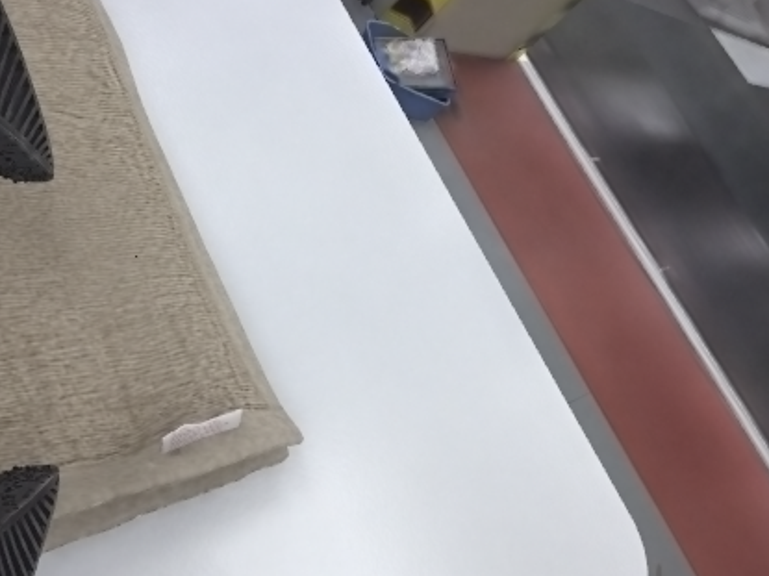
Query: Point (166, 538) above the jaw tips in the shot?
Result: No.
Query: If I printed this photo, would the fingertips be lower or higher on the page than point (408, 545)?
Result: In the photo, the fingertips appear higher than point (408, 545).
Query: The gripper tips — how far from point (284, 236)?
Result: The gap from the gripper tips to point (284, 236) is around 188 mm.
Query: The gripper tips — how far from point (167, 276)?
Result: The gap from the gripper tips to point (167, 276) is around 101 mm.
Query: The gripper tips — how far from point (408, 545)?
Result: The gap from the gripper tips to point (408, 545) is around 197 mm.
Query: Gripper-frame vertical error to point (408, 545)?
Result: The up/down move of the end effector in its own frame that lines it up with point (408, 545) is 99 mm down.
